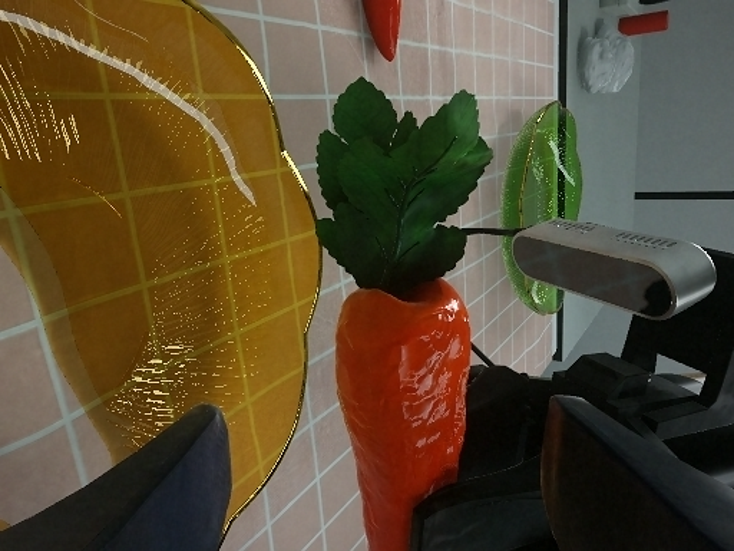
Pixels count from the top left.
<question>Going 100 centimetres along the direction the fingers point: short of point [440, 16] still? Answer yes or no.</question>
<answer>No</answer>
<question>Please say whether point [440, 16] lies to the right of the robot's hand. Answer yes or no.</question>
<answer>Yes</answer>
<question>How far must I translate sideways so my jaws align with point [347, 544] in centimetres? Roughly is fine. Answer in a sentence.</question>
<answer>Lining my fingers up with point [347, 544] takes a sideways move of 2 centimetres left.</answer>
<question>If we only count the gripper's forward direction, how far is point [529, 540] from the fingertips in centimetres? Roughly is fine. Answer in a sentence.</question>
<answer>Only counting the approach direction, point [529, 540] is forward of the fingertip plane by 5 centimetres.</answer>
<question>Camera view: point [529, 540] left or right of the gripper? Answer in a sentence.</question>
<answer>With respect to the fingers, point [529, 540] is located on the right.</answer>
<question>Would moving the gripper 47 centimetres in its pointing direction leave it still before point [347, 544]? Answer yes or no.</question>
<answer>No</answer>
<question>Find how much point [529, 540] is above or below the end effector axis, per the wrist camera. I need it in centimetres. Roughly is fine. Answer in a sentence.</question>
<answer>The up/down move of the end effector in its own frame that lines it up with point [529, 540] is 6 centimetres down.</answer>
